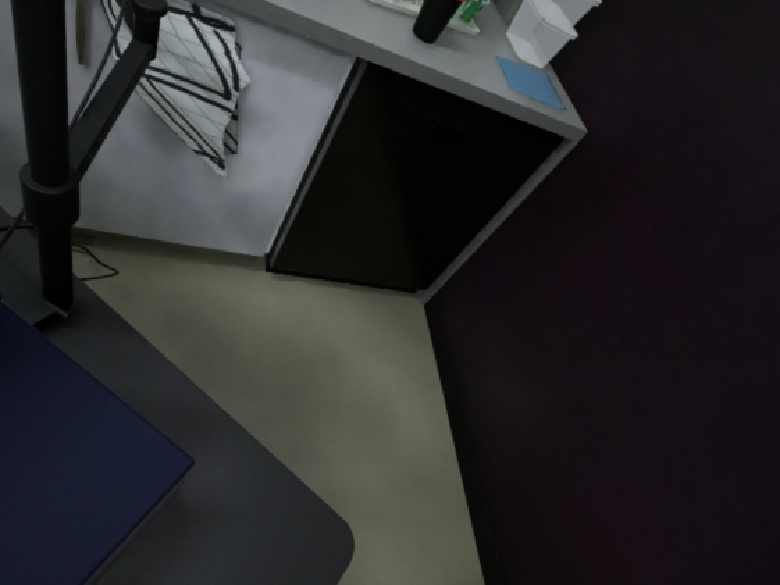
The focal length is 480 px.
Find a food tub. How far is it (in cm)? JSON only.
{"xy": [527, 29], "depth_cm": 137.6}
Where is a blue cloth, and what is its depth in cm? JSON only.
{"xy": [547, 93], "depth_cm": 134.3}
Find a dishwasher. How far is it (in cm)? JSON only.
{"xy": [452, 154], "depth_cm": 134.4}
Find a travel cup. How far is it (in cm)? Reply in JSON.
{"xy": [438, 2], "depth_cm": 107.8}
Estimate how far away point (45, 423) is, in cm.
38.2
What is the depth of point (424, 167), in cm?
136.6
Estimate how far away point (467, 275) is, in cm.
175.0
